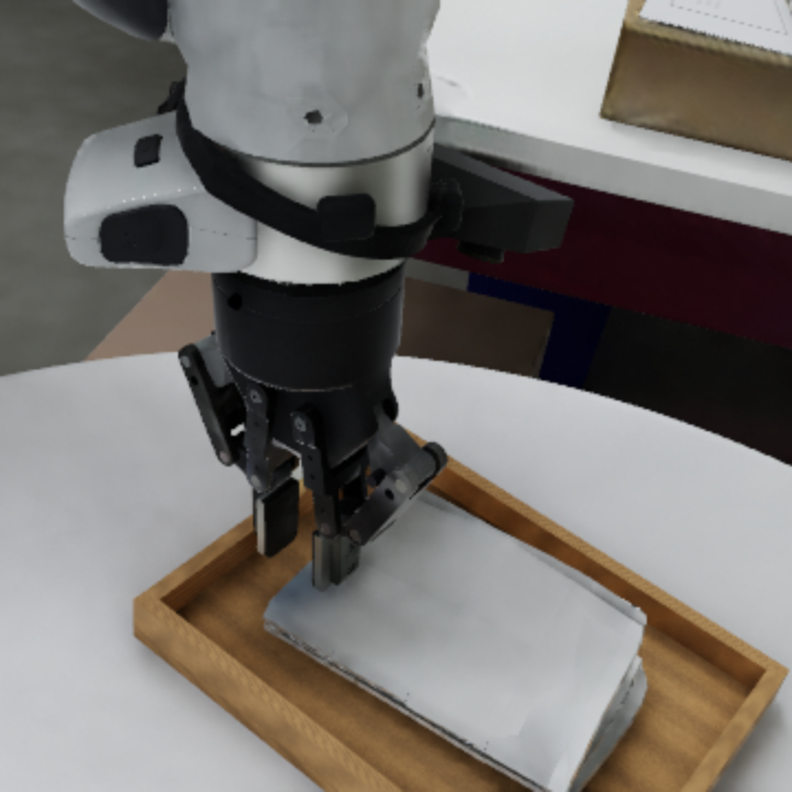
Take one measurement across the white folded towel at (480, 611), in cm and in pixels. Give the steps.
True span: about 8.9 cm
Opposite edges: (415, 719), (523, 542)
Span in the image = sqrt((523 - 415)^2 + (719 - 542)^2) = 207 px
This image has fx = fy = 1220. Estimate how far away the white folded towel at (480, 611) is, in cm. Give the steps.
Depth = focal length * true span / span in the image = 1220 * 8.9 / 207 = 52.5 cm
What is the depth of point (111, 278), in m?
2.014
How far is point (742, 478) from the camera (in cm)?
69.7
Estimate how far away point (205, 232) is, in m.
0.415
